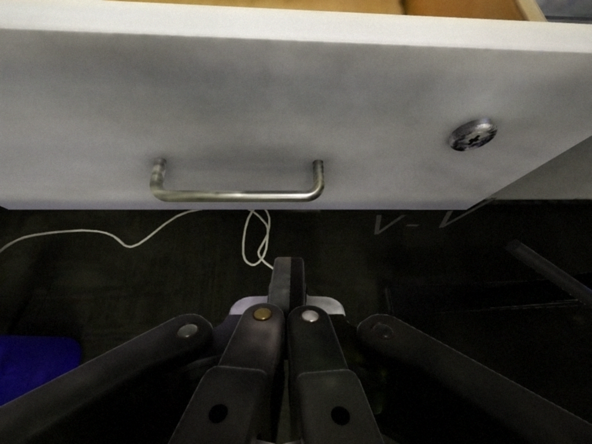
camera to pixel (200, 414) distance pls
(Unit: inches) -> ~1.6 inches
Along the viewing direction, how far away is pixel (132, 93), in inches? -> ~4.6 inches
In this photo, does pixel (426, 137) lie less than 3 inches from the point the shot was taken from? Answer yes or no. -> no
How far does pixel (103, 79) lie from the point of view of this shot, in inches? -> ~4.3 inches
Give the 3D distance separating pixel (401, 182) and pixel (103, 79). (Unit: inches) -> ~7.5 inches
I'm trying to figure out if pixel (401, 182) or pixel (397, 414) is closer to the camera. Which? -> pixel (397, 414)
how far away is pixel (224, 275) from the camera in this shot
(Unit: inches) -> ~33.3 inches
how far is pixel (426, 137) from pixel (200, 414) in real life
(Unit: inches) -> ~6.4 inches
